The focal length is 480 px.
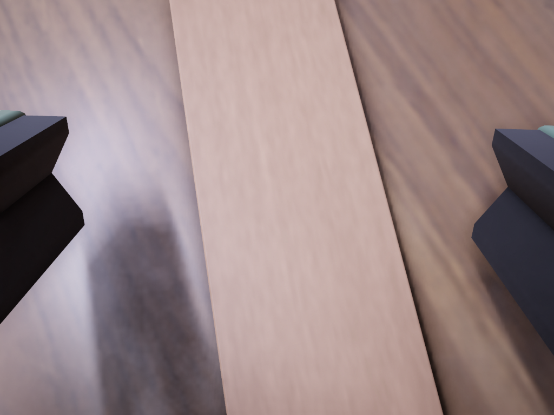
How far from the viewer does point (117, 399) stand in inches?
3.89

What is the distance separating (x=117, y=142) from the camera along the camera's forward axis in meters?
0.116

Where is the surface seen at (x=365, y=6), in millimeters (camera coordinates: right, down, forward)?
(23, -53, 126)

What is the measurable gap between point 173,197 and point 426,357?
0.064m

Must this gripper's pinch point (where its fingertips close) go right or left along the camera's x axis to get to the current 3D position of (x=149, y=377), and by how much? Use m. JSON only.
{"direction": "left", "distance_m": 0.027}

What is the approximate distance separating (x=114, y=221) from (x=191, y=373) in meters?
0.038

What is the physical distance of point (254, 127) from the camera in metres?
0.104

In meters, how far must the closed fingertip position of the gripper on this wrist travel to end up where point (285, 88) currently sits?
0.018

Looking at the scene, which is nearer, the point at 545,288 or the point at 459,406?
the point at 545,288

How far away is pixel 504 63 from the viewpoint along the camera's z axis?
0.120m

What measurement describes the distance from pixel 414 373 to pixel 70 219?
0.069 meters

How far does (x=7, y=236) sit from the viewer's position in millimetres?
72

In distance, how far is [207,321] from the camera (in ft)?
0.338

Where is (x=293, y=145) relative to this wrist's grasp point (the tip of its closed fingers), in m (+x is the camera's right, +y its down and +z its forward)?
(0.003, -0.003, 0.004)

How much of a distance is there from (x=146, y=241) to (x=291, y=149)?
0.039m

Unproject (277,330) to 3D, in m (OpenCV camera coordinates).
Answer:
(0.000, 0.023, 0.092)

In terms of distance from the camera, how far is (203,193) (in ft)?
0.329

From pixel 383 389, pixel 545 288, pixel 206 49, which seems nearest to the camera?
pixel 545 288

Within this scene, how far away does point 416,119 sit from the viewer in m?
0.116

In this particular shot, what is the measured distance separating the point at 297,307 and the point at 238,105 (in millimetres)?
46

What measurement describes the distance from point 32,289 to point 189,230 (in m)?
0.036

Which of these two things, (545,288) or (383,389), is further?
(383,389)

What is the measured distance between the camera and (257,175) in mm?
101

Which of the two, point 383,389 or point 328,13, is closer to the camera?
point 383,389

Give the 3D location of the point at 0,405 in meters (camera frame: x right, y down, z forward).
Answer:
(-0.057, 0.041, 0.099)

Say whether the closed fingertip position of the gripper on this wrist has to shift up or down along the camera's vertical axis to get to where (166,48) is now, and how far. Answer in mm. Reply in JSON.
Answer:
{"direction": "up", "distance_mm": 31}

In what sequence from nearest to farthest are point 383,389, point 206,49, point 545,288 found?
1. point 545,288
2. point 383,389
3. point 206,49
